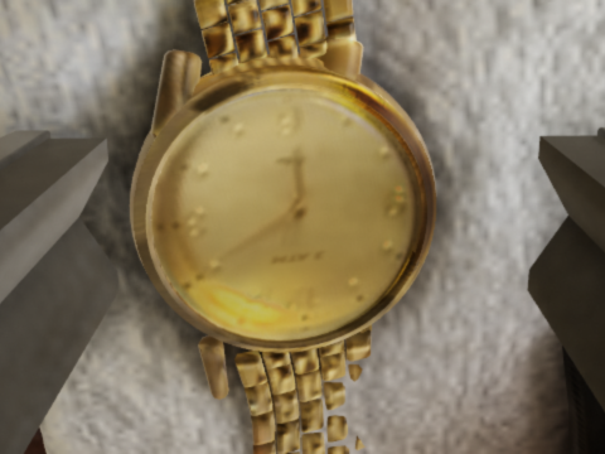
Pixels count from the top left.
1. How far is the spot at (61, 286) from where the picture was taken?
9.5 cm.
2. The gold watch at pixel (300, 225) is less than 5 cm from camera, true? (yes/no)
No.
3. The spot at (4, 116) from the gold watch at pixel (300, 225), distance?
4.3 cm.
